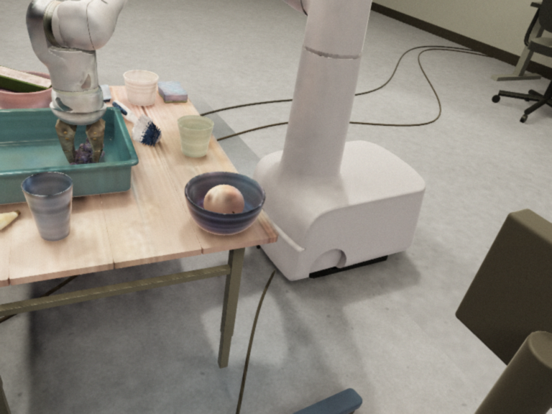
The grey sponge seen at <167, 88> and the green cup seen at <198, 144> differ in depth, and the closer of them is the green cup.
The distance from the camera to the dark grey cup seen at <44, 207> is 69.1 cm.
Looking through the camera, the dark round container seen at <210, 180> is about 86.2 cm away.
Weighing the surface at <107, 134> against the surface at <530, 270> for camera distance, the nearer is the surface at <530, 270>.
